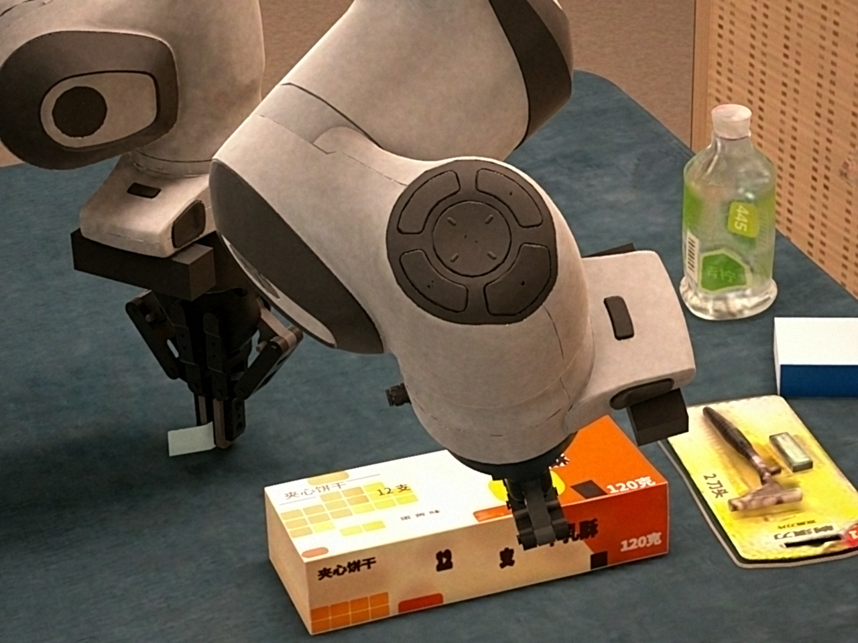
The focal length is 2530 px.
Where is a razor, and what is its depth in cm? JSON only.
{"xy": [751, 461], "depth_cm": 160.0}
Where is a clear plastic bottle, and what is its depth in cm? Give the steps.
Pixel: (747, 199)
Edges: (682, 224), (775, 224)
Size in the image = 775 − 682 = 93 px
Physical size ≈ 6.5 cm
Depth = focal length × physical size / size in the image = 2530 × 6.5 / 93 = 176.8 cm
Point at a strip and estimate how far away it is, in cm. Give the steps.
Pixel: (196, 443)
Edges: (169, 442), (213, 435)
Size in the image = √((213 − 169)² + (442 − 435)²) = 45 px
Physical size ≈ 3.0 cm
Depth = focal length × physical size / size in the image = 2530 × 3.0 / 45 = 168.7 cm
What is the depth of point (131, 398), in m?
1.740
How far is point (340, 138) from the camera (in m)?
1.065
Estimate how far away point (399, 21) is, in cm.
108.7
